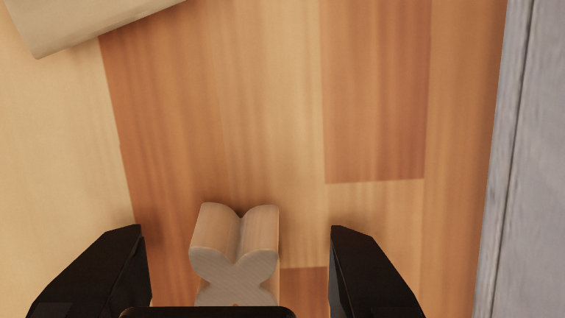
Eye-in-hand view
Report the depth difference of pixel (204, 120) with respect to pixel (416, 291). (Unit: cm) -2.5 cm
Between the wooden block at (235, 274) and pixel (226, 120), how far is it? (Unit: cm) 4.3 cm
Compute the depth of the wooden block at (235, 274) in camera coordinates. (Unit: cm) 14.4 cm
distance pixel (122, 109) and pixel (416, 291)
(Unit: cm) 11.1 cm
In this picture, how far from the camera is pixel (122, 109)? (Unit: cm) 15.1 cm
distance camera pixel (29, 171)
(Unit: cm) 15.9 cm
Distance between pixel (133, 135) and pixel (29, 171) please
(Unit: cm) 3.5 cm
